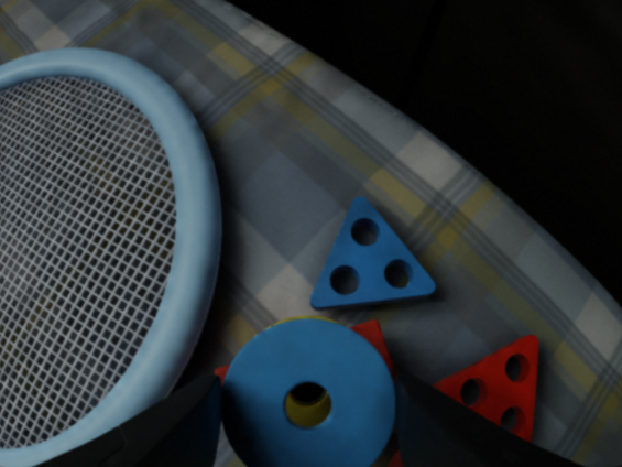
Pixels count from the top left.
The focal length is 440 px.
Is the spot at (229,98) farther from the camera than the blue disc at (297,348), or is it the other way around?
the spot at (229,98)
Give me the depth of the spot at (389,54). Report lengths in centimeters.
roughly 74.9 cm
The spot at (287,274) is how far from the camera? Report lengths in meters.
roughly 0.182 m
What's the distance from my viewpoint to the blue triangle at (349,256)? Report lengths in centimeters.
roughly 17.5 cm
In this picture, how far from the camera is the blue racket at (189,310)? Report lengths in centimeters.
roughly 15.9 cm
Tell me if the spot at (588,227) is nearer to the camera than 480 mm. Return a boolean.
false
